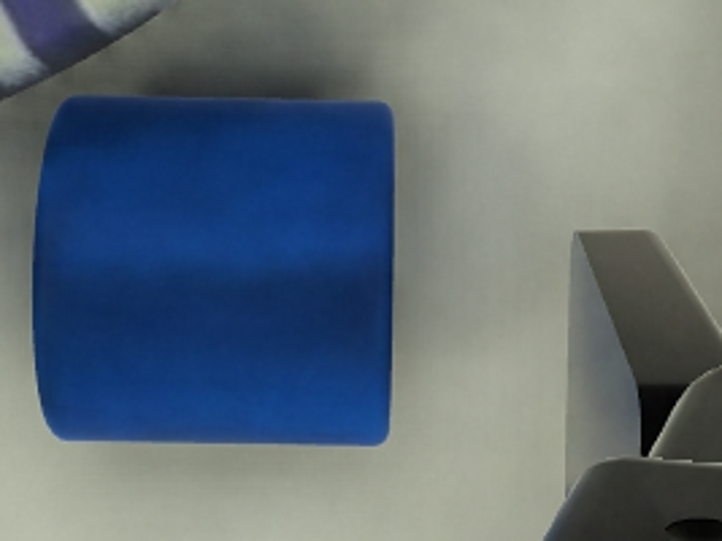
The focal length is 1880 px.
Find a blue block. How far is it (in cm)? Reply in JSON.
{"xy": [155, 261], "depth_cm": 14.4}
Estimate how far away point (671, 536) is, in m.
0.062
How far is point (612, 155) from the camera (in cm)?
17.2
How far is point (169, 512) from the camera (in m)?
0.176
